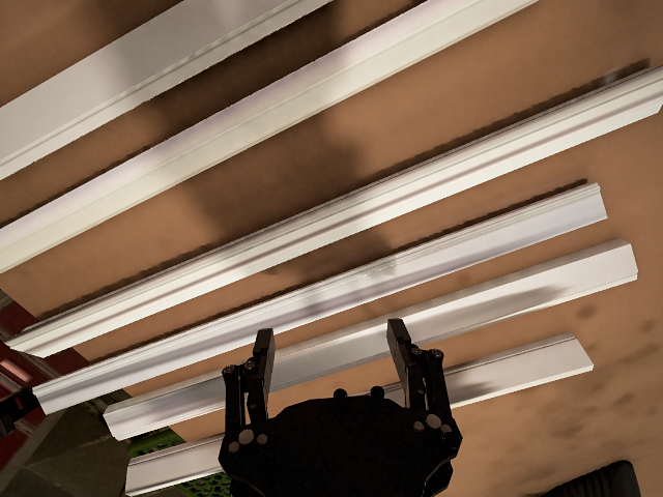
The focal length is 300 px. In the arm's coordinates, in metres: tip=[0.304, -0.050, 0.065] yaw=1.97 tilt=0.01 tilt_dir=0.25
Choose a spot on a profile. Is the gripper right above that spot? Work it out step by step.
Profile: at (563, 283)
Where the gripper would land: (325, 271)
Gap right in the image ≈ 0.194 m
Gap up in the image ≈ -0.018 m
Image right, in the arm's axes = (cos(yaw), sin(yaw)) = (cos(1.97), sin(1.97)) = (-0.389, 0.921)
Image up, in the arm's axes = (-sin(yaw), cos(yaw)) = (-0.921, -0.389)
Move = gap right · image right + gap up · image up = 0.194 · (-0.389, 0.921) + (-0.018) · (-0.921, -0.389) = (-0.059, 0.186) m
Goal = tip + move = (0.304, -0.050) + (-0.059, 0.186) = (0.245, 0.136) m
Length of the move = √((-0.059)² + 0.186²) = 0.195 m
Lined up (within 0.02 m)? 0.195 ≥ 0.02, so no
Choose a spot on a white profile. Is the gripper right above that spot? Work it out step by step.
White profile: at (432, 256)
Where the gripper would land: (325, 271)
Gap right in the image ≈ 0.082 m
Gap up in the image ≈ 0.015 m
Image right, in the arm's axes = (cos(yaw), sin(yaw)) = (cos(1.97), sin(1.97)) = (-0.389, 0.921)
Image up, in the arm's axes = (-sin(yaw), cos(yaw)) = (-0.921, -0.389)
Move = gap right · image right + gap up · image up = 0.082 · (-0.389, 0.921) + 0.015 · (-0.921, -0.389) = (-0.046, 0.070) m
Goal = tip + move = (0.304, -0.050) + (-0.046, 0.070) = (0.258, 0.020) m
Length of the move = √((-0.046)² + 0.070²) = 0.084 m
Lined up (within 0.02 m)? 0.084 ≥ 0.02, so no
